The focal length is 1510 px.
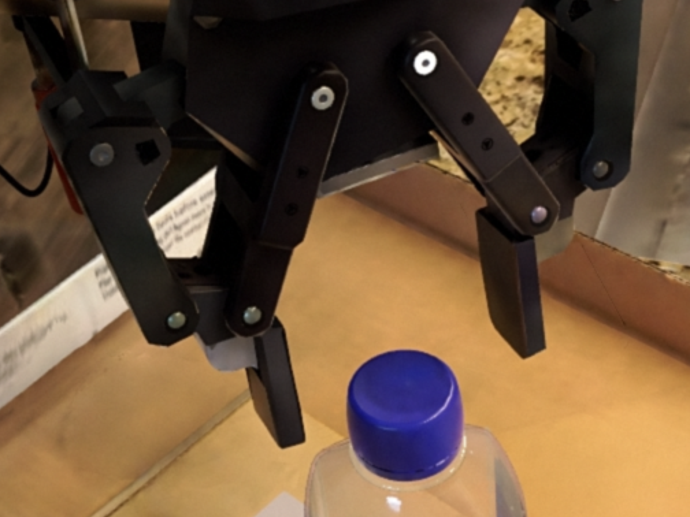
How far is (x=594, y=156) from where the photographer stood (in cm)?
37.1

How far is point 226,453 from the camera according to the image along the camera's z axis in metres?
0.617

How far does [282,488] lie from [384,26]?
30.4 cm

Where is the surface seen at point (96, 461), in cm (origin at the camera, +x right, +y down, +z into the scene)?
(-10.8, 8.9, 65.5)

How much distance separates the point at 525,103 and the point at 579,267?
162 mm

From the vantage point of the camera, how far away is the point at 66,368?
0.699m

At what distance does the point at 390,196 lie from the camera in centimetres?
74.9

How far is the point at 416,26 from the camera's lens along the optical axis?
338 mm

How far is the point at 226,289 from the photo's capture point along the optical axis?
0.355 metres

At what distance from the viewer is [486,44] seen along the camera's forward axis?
1.148 ft

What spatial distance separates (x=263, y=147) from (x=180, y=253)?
0.400 metres

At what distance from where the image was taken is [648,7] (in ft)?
3.350

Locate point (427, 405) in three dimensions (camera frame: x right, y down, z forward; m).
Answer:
(0.021, 0.038, 0.387)

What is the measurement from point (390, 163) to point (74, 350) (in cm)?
38.4

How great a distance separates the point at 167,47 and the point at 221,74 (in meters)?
0.018

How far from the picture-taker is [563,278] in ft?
2.275

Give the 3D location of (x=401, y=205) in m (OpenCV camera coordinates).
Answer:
(0.028, -0.026, 0.746)

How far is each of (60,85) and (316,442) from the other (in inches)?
11.67
